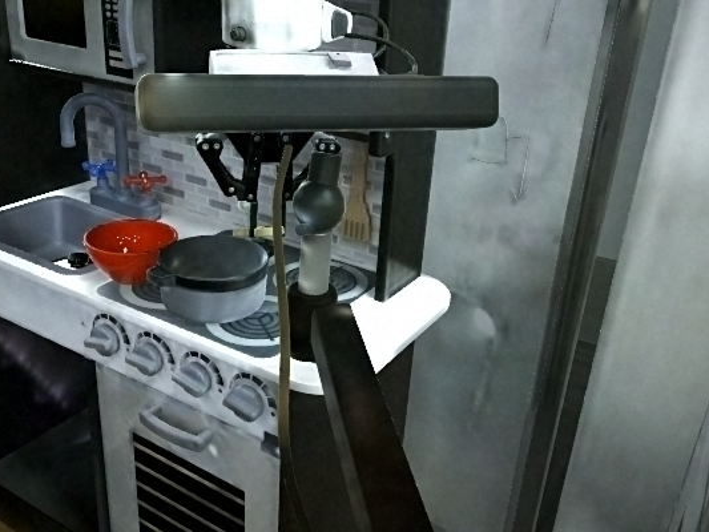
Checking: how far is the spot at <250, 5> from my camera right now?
0.604m

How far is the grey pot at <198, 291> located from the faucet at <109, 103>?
0.397m

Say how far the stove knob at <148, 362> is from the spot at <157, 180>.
0.334m

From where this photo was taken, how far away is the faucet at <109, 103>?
1.038m

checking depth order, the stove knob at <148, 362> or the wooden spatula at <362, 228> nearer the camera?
The stove knob

